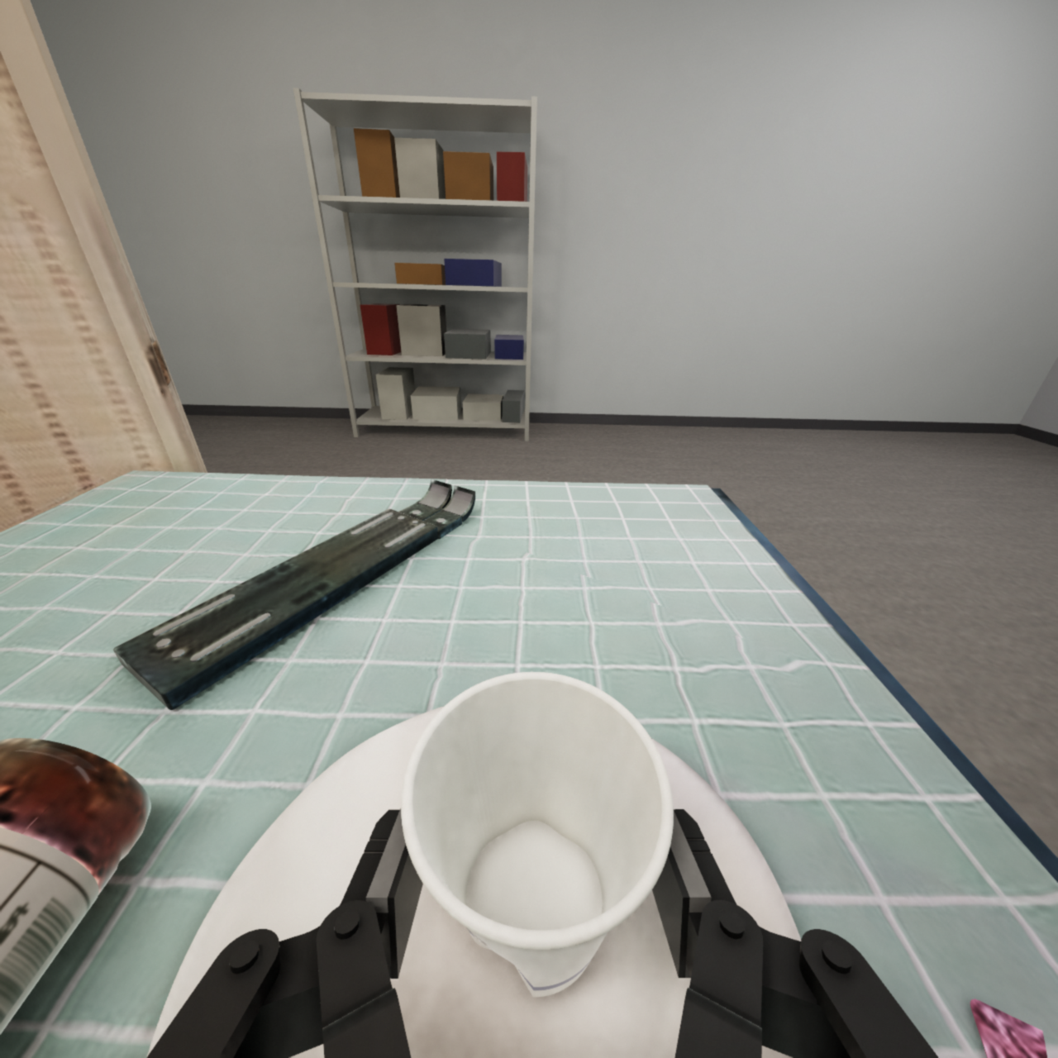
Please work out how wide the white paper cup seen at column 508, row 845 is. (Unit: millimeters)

69

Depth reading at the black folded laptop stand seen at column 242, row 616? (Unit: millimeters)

276

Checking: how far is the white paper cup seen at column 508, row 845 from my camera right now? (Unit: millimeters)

171

